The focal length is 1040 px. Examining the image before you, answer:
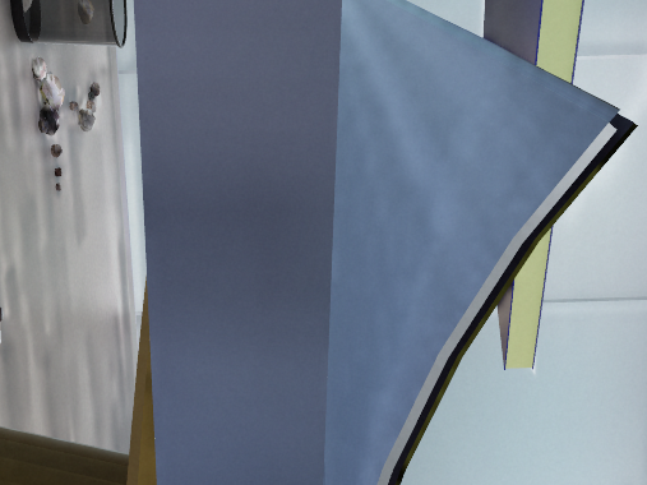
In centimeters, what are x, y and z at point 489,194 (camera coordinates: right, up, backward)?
(1.0, 0.3, -6.1)

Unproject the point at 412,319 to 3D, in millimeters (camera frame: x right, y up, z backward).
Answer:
(5, -5, -63)

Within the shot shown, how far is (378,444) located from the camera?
0.203ft

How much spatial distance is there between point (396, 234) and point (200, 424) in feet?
0.071

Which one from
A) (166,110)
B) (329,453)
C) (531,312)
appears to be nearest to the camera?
(166,110)

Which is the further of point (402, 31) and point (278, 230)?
point (402, 31)

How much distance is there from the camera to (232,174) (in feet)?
0.177

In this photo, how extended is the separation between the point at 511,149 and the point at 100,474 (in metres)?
0.346

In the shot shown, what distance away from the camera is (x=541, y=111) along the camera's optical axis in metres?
0.061

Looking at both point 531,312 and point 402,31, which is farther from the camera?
point 531,312

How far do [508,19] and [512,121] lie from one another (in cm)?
33.4

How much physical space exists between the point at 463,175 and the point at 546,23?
25.5 cm

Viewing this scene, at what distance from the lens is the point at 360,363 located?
71 millimetres

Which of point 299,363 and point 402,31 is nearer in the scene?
point 299,363

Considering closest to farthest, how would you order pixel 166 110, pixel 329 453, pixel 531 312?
1. pixel 166 110
2. pixel 329 453
3. pixel 531 312

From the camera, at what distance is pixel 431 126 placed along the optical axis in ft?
0.245

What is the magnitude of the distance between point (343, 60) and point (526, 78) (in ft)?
0.154

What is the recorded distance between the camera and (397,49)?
91 millimetres

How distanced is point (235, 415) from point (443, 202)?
0.77 inches

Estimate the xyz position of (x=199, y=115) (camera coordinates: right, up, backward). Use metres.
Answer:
(-0.006, 0.007, -0.053)

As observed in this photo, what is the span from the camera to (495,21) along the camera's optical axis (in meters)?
0.430

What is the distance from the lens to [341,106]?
104 mm

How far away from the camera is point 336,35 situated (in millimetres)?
52
